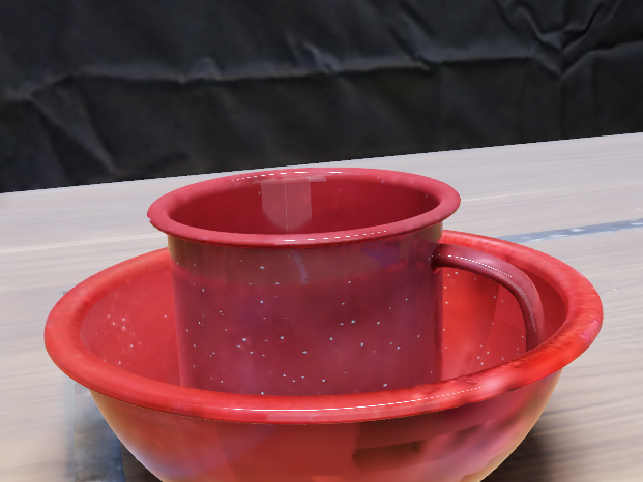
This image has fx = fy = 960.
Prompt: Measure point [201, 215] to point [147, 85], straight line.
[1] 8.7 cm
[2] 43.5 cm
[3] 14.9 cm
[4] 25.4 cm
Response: 2

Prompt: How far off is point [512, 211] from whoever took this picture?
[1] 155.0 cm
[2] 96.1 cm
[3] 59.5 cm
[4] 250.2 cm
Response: 3

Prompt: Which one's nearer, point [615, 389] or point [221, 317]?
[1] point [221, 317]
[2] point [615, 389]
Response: 1

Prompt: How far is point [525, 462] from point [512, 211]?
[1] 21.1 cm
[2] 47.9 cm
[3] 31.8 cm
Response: 3

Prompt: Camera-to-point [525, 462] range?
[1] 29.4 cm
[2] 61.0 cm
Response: 1

